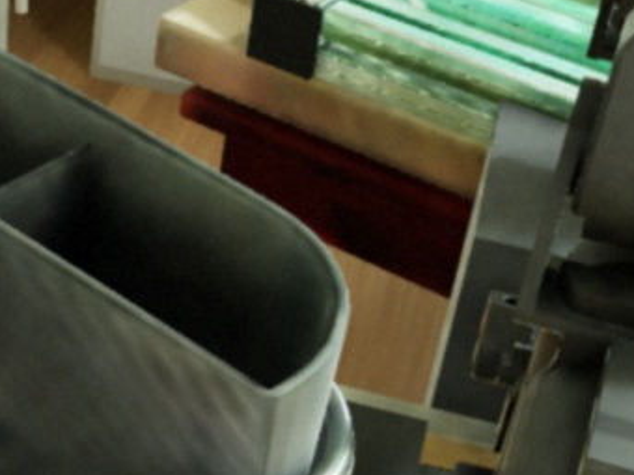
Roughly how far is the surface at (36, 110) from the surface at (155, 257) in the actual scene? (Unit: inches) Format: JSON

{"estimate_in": 2.1}

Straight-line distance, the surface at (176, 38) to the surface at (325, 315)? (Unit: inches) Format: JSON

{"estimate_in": 20.4}

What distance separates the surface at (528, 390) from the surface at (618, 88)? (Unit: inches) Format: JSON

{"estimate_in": 3.8}

